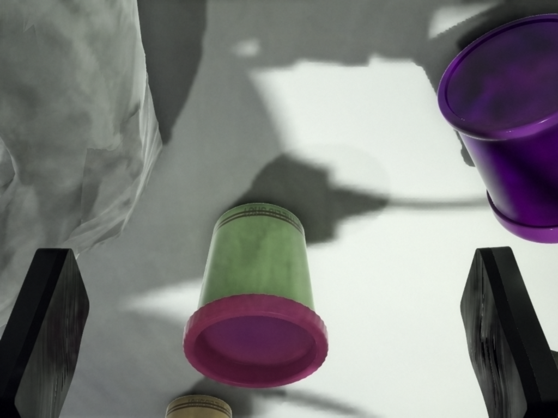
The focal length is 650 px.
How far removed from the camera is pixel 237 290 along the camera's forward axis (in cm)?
21.8

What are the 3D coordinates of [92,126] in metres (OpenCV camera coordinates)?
(-0.045, -0.020, 0.157)

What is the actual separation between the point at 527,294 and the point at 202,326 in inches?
4.63

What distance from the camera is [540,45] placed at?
7.29 inches

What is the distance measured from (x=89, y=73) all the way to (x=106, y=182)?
0.043m

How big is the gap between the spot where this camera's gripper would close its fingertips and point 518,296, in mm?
56

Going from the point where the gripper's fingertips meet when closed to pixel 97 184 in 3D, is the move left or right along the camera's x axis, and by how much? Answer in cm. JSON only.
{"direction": "left", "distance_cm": 4.9}

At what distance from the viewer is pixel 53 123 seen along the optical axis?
147mm

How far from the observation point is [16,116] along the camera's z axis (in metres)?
0.139

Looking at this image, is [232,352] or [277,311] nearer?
[277,311]

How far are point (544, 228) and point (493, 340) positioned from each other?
8.9cm

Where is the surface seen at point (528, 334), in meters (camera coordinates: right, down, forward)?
(0.045, 0.023, 0.118)

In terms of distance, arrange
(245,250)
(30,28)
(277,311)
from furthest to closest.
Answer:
(245,250)
(277,311)
(30,28)

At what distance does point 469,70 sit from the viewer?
0.194 meters

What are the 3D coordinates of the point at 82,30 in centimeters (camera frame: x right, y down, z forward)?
(-4.1, -3.7, 13.6)

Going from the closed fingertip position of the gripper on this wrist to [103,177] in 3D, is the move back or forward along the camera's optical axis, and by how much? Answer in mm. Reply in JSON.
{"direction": "forward", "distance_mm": 25}

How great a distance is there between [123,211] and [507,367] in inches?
4.98

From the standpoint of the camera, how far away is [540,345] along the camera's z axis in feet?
0.380

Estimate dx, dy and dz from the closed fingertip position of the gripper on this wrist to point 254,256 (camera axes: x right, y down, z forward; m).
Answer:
(-0.008, 0.011, 0.077)

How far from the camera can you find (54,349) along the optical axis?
12.5 cm

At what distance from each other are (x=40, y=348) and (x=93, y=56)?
0.210 feet

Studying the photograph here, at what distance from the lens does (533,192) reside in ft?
0.623

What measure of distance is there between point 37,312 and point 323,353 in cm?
12.5

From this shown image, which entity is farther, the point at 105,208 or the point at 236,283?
the point at 236,283

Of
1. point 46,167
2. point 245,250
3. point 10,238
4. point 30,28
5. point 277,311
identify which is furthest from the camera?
point 245,250

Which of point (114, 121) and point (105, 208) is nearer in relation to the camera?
point (114, 121)

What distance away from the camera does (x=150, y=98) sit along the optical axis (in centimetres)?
20.5
